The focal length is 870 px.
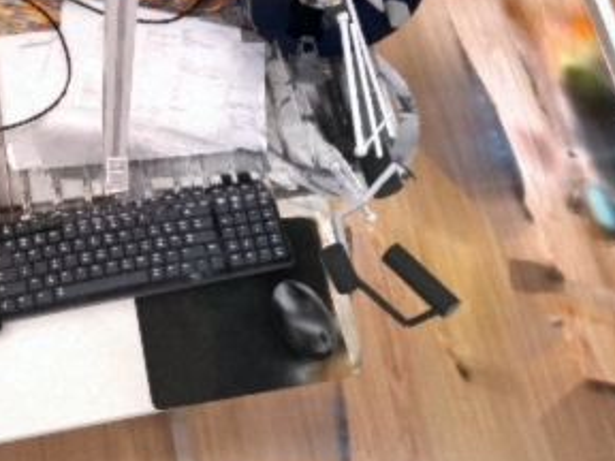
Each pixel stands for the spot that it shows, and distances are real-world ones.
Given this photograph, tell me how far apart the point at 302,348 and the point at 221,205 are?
219mm

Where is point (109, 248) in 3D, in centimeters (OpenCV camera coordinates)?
(-25.3, 2.3, 108.6)

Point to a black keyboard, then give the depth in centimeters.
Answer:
(103,261), 108.1 centimeters

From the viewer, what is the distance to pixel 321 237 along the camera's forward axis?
1192 mm

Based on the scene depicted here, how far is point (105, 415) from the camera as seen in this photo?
1013 millimetres

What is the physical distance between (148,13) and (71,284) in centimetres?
44.3

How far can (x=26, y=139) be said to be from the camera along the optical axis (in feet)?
3.718

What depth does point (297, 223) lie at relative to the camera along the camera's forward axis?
1189 mm

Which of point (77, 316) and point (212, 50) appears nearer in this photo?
point (77, 316)

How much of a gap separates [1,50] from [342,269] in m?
0.581

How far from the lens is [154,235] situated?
1.109 m

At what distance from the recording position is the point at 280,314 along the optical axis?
1.099 meters

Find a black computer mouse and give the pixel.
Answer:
(308, 314)

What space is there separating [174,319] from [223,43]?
0.430 metres

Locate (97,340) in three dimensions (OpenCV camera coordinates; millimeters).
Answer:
(-262, 137, 1052)

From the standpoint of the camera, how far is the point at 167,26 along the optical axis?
126.5cm

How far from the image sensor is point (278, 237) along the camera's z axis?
3.753 ft
